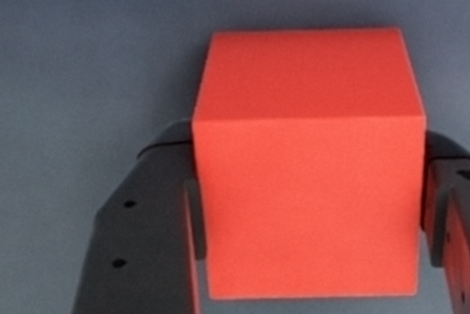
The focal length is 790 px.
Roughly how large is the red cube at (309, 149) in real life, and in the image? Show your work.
Real size ≈ 4.0 cm
Endpoints: (306, 30), (313, 295)
Size in the image = √((313 − 306)² + (295 − 30)²) = 265 px
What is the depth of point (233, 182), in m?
0.106
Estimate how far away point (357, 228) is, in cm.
10.9
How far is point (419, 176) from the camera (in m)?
0.105
